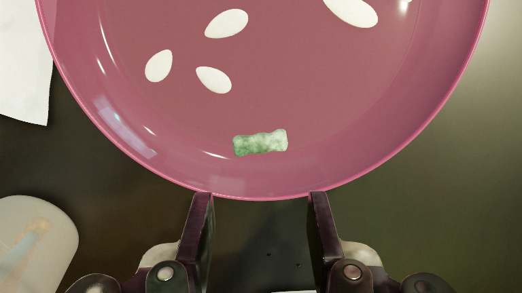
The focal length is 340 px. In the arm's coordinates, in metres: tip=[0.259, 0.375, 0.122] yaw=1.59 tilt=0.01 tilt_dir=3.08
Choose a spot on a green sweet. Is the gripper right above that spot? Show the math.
Green sweet: pixel (280, 140)
Spot straight below the gripper: (260, 153)
Offset right in the picture ≈ 0.010 m
Offset up in the picture ≈ 0.008 m
Picture right, in the arm's axes = (cos(yaw), sin(yaw)) = (cos(1.59), sin(1.59)) = (-0.019, 1.000)
Picture up, in the arm's axes = (-sin(yaw), cos(yaw)) = (-1.000, -0.019)
Move = offset right * picture right + offset up * picture up = 0.010 * (-0.019, 1.000) + 0.008 * (-1.000, -0.019) = (-0.008, 0.010) m
Goal = tip + move = (0.259, 0.375) + (-0.008, 0.010) = (0.251, 0.385) m
Length of the move = sqrt((-0.008)^2 + 0.010^2) = 0.013 m
Lined up (within 0.02 m)? 0.013 < 0.02, so yes
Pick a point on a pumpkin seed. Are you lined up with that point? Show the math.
Pumpkin seed: pixel (236, 20)
Spot straight below the gripper: (260, 153)
Offset right in the picture ≈ -0.011 m
Offset up in the picture ≈ 0.068 m
Picture right, in the arm's axes = (cos(yaw), sin(yaw)) = (cos(1.59), sin(1.59)) = (-0.019, 1.000)
Picture up, in the arm's axes = (-sin(yaw), cos(yaw)) = (-1.000, -0.019)
Move = offset right * picture right + offset up * picture up = -0.011 * (-0.019, 1.000) + 0.068 * (-1.000, -0.019) = (-0.068, -0.012) m
Goal = tip + move = (0.259, 0.375) + (-0.068, -0.012) = (0.191, 0.363) m
Length of the move = sqrt((-0.068)^2 + (-0.012)^2) = 0.069 m
Lined up (within 0.02 m)? 0.069 >= 0.02, so no
